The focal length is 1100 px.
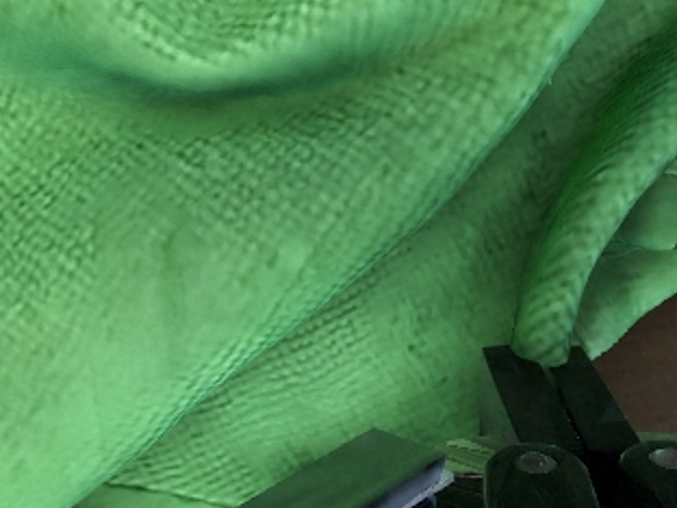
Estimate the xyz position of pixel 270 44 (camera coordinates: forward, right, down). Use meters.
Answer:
(0.148, -0.009, -0.028)

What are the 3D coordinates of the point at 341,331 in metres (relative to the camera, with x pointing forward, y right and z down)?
(0.187, 0.001, 0.013)

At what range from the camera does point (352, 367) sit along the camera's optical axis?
190 millimetres

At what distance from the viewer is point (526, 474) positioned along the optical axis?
122 millimetres

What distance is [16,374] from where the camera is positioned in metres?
0.163

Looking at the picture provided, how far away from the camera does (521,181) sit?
18.1cm

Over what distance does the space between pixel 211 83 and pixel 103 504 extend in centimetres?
8.4

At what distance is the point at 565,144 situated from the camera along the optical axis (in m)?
0.178

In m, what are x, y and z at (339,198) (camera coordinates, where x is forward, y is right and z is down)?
(0.151, 0.000, -0.008)

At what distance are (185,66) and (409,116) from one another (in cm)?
3.1

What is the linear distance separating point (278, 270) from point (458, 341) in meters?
0.047

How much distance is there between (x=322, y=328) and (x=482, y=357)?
33mm

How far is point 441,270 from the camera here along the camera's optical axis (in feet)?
0.606

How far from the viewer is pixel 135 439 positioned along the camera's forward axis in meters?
0.168

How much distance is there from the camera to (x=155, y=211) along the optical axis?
15.8 cm

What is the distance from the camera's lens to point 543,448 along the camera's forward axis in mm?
129
